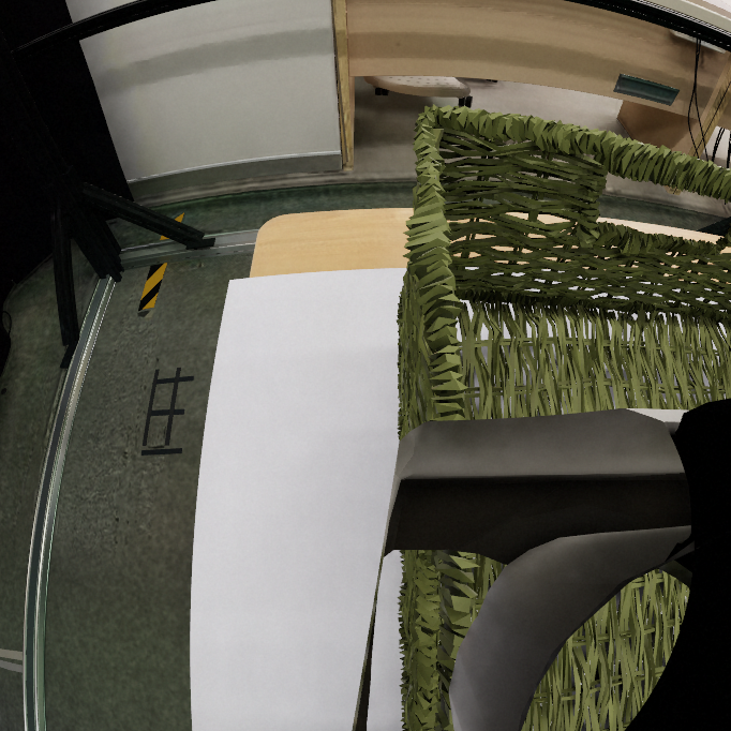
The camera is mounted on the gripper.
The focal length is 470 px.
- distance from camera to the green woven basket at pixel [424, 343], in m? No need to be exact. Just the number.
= 0.12
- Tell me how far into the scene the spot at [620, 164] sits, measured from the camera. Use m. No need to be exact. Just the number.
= 0.16
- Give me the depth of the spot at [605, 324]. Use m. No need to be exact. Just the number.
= 0.25
